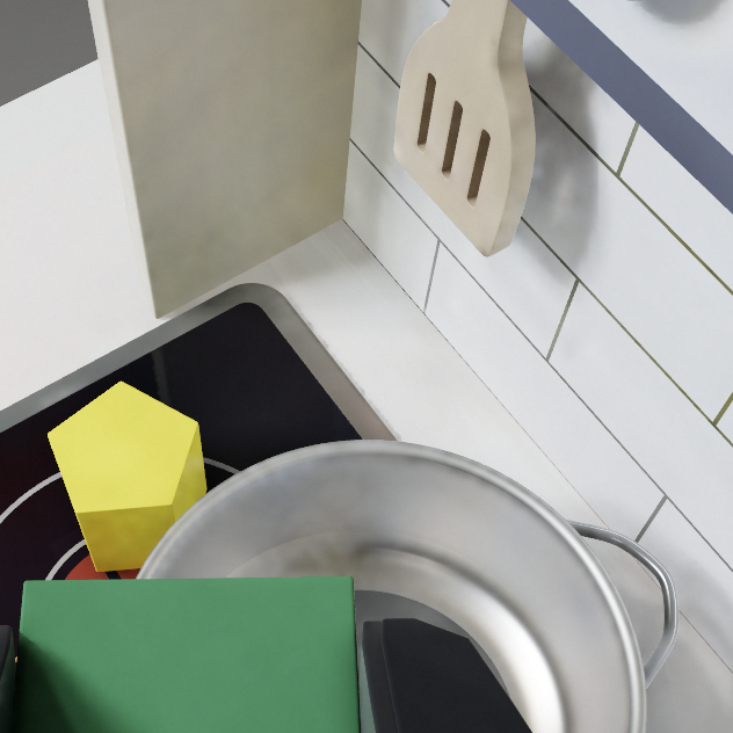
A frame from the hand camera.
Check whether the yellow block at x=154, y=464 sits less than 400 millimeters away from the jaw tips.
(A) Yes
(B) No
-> (A)
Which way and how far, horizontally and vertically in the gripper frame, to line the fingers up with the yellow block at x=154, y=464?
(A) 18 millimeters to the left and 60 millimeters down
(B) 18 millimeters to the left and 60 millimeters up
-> (A)
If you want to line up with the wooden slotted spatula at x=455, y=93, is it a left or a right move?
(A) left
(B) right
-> (B)
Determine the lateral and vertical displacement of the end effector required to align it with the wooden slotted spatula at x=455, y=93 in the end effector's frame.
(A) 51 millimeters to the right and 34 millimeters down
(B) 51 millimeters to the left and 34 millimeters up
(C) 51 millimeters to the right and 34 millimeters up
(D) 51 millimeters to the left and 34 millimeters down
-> (C)
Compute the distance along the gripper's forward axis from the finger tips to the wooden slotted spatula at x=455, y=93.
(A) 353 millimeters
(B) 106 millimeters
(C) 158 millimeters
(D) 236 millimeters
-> (C)
